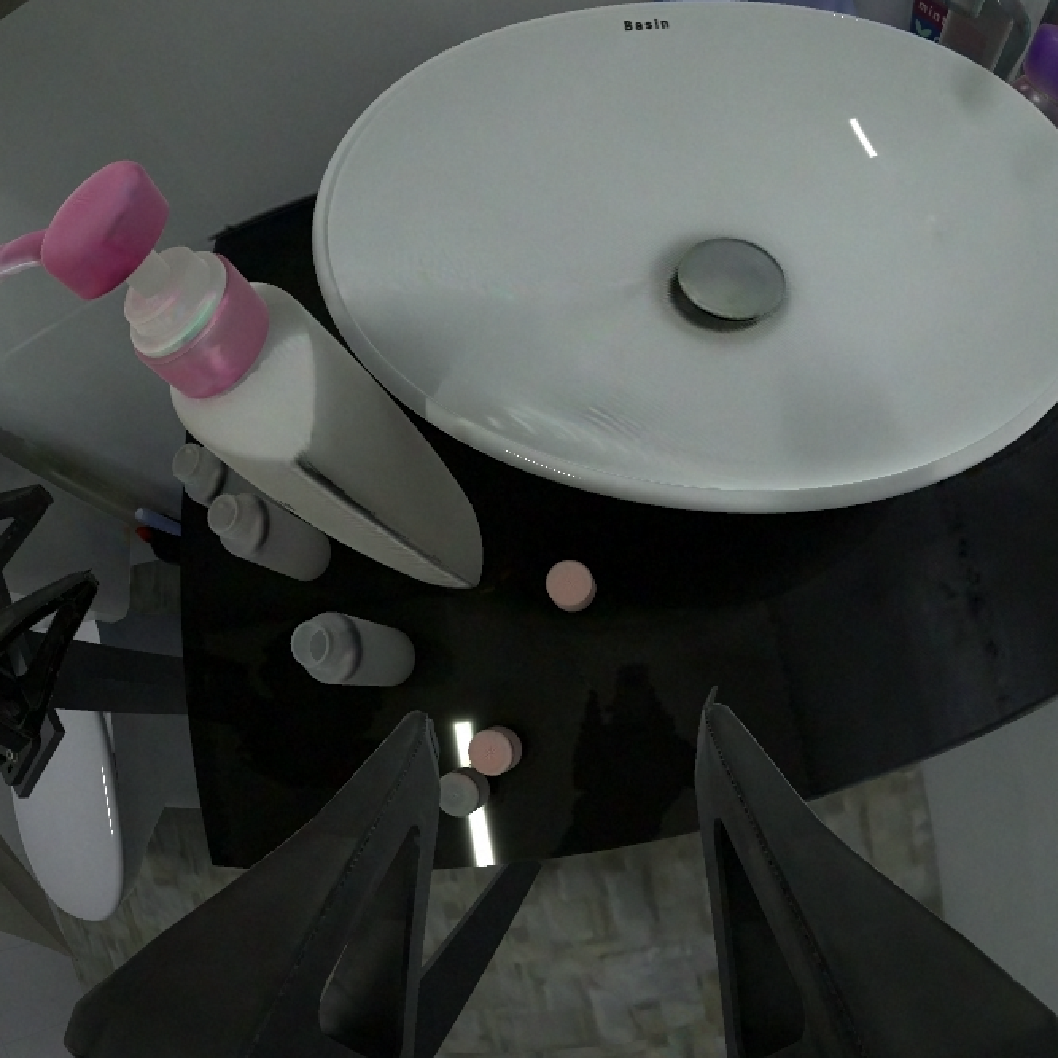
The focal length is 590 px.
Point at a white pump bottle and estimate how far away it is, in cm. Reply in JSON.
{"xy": [314, 458], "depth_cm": 15.1}
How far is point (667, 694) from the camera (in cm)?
29.0
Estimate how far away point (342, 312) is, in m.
0.21
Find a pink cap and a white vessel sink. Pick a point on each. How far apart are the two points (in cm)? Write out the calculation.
Pink cap: at (573, 584), depth: about 29.2 cm
White vessel sink: at (942, 182), depth: about 29.5 cm
Gap across the image: about 33.2 cm
Depth gap = 29.5 - 29.2 = 0.3 cm
Distance = sqrt(gap across the image^2 + depth gap^2) = sqrt(33.2^2 + 0.3^2) = 33.2 cm
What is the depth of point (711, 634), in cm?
29.8
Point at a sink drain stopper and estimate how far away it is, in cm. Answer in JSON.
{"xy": [748, 283], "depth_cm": 33.5}
